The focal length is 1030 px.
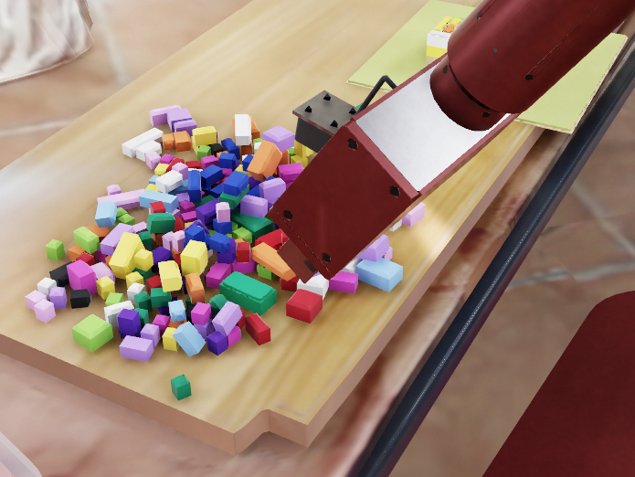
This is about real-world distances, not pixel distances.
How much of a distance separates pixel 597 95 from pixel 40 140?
1.122 m

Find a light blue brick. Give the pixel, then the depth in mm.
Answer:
(383, 279), 628 mm

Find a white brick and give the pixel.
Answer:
[139,141]

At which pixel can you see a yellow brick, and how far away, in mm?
[123, 254], 634 mm

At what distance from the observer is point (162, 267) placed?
0.622m

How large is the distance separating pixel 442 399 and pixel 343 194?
84.1cm

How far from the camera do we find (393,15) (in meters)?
0.969

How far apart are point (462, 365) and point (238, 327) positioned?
735 millimetres

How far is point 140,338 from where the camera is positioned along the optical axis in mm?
585

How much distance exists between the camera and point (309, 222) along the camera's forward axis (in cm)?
45.5

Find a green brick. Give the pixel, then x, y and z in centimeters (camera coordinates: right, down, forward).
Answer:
(239, 282), at (-4.7, 2.7, 62.1)

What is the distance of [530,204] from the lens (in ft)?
2.472

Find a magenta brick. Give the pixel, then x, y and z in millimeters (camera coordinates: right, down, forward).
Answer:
[78, 270], at (-145, 19, 625)

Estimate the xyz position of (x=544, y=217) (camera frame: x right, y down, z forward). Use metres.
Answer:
(0.166, -0.016, 0.751)

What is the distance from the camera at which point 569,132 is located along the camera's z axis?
0.786 meters

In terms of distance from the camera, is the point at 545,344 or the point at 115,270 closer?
the point at 115,270

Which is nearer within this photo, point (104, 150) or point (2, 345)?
point (2, 345)

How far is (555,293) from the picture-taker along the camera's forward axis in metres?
1.399

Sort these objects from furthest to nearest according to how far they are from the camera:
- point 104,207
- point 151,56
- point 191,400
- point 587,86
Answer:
point 151,56 → point 587,86 → point 104,207 → point 191,400

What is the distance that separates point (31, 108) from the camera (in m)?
1.838

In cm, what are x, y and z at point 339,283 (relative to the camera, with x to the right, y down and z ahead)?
(1.3, 2.8, 62.8)

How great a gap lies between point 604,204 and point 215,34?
0.843m
